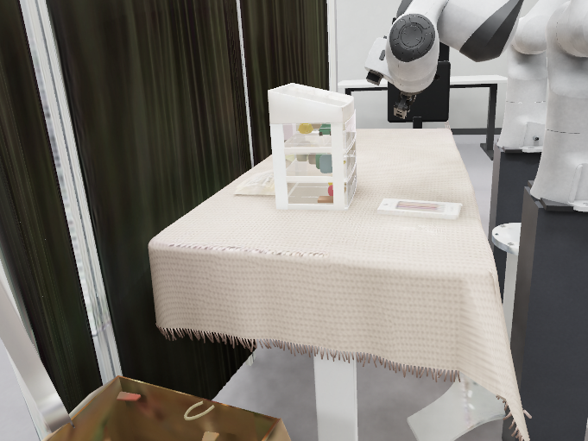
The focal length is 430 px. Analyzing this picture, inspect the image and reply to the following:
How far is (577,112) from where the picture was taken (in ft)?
2.508

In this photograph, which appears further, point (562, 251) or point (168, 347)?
point (168, 347)

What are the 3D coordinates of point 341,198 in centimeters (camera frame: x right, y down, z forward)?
(9.7, -4.6, 86.9)

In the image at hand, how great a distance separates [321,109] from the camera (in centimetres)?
80.8

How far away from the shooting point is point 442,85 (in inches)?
104.97

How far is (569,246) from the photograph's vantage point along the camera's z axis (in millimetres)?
843

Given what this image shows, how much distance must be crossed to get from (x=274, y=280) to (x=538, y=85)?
99.7cm

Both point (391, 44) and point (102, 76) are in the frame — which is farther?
point (102, 76)

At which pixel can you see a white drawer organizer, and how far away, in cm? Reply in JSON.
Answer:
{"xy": [300, 102], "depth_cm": 81.3}

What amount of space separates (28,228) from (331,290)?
0.490 meters

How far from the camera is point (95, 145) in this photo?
852 mm

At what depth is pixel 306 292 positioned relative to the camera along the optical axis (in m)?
0.732

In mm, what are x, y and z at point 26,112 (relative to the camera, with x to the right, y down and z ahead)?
(-439, -179, 715)

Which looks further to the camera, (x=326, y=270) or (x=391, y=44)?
(x=326, y=270)

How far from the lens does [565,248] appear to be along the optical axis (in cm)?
84.6

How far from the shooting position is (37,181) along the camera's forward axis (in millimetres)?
752

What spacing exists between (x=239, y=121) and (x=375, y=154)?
49.0cm

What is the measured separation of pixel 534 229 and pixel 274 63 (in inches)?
47.29
